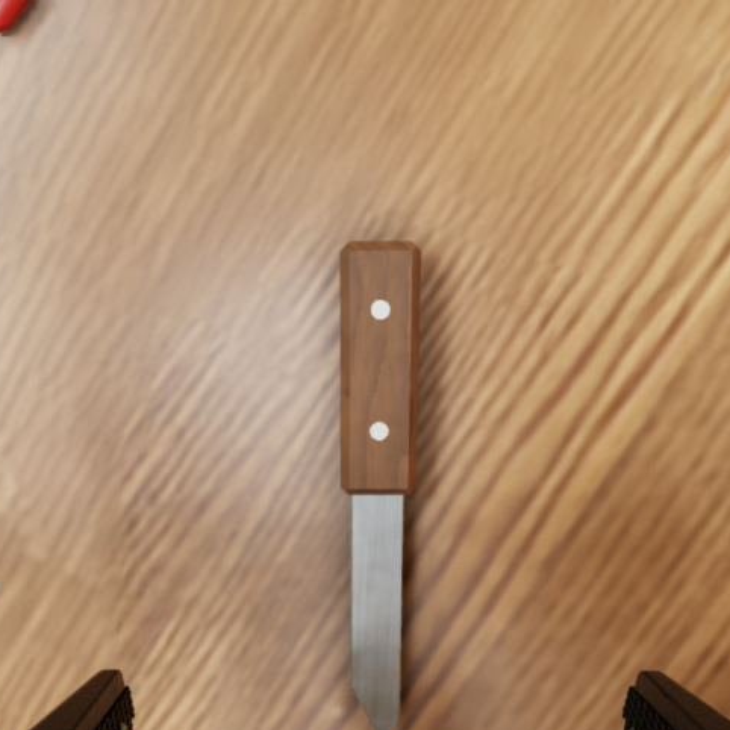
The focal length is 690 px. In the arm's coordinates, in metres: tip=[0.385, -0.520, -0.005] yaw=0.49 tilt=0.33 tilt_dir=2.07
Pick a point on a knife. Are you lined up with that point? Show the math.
Knife: at (379, 344)
Spot straight below the gripper: (371, 573)
Offset right in the picture ≈ 0.001 m
Offset up in the picture ≈ 0.053 m
Picture right, in the arm's axes = (cos(yaw), sin(yaw)) = (cos(0.49), sin(0.49)) = (0.882, 0.471)
Picture up, in the arm's axes = (-sin(yaw), cos(yaw)) = (-0.471, 0.882)
Move = offset right × picture right + offset up × picture up = 0.001 × (0.882, 0.471) + 0.053 × (-0.471, 0.882) = (-0.024, 0.047) m
Target = tip + move = (0.385, -0.520) + (-0.024, 0.047) = (0.361, -0.473) m
Distance to move = √((-0.024)² + 0.047²) = 0.053 m
Lined up (within 0.02 m)? 0.053 ≥ 0.02, so no
